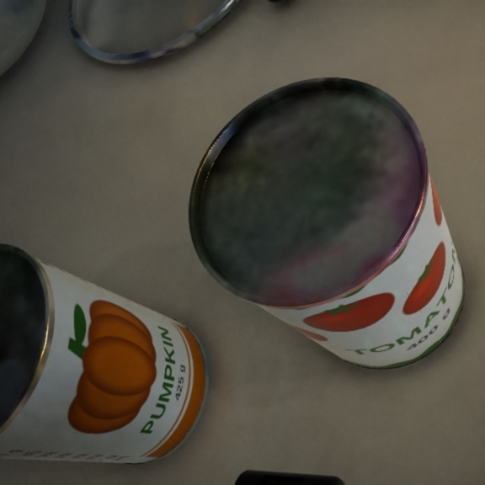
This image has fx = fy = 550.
**Question:** What distance separates the pumpkin container @ (112, 389) from the tin can @ (359, 250)? No need to be exact. Say it as you would aloud.
**Answer:** Twelve centimetres

**Question:** Before I do anything, I need to know how wide the tin can @ (359, 250) is. No need to be exact. Say it as you would aloud.
**Answer:** Seven centimetres

**Question:** Which one is deeper in the image, the pumpkin container or the tin can @ (359, 250)?
**Answer:** The pumpkin container

